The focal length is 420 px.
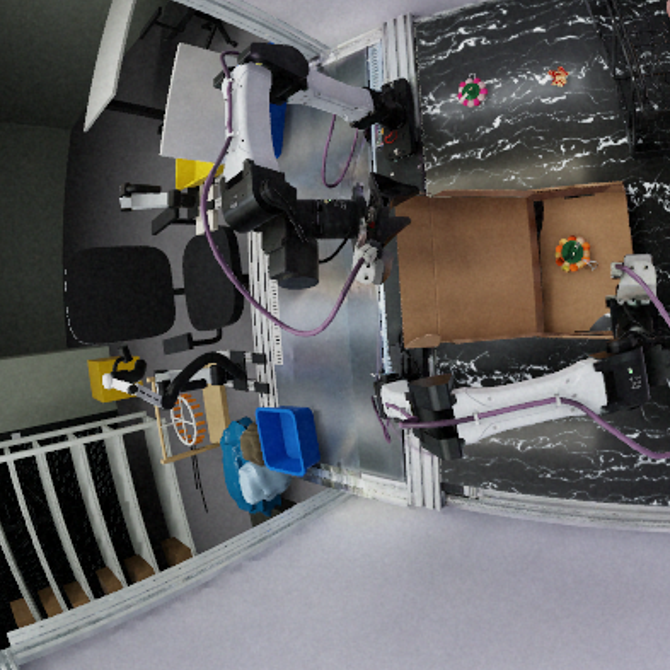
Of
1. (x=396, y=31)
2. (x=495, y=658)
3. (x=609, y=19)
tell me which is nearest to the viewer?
(x=495, y=658)

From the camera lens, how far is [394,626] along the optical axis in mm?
583

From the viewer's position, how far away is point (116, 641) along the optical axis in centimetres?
53.5

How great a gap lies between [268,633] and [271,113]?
1.231m

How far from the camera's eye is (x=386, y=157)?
2.894 ft

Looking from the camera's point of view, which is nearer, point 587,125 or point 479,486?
point 587,125

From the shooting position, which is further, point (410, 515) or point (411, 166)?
point (410, 515)

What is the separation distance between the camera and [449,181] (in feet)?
2.689

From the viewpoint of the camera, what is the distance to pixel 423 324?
683 mm

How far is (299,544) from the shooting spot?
0.885m

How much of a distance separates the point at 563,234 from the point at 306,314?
0.682 metres

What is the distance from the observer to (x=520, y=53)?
0.669m

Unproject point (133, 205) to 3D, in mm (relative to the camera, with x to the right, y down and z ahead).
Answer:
(-742, -452, 1356)

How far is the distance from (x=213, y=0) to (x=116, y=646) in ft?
4.361

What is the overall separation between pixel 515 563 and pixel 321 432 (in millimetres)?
619

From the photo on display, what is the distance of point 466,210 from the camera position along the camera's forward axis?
2.193ft

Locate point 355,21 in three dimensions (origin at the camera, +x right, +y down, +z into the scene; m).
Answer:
(0.020, -0.810, 0.876)
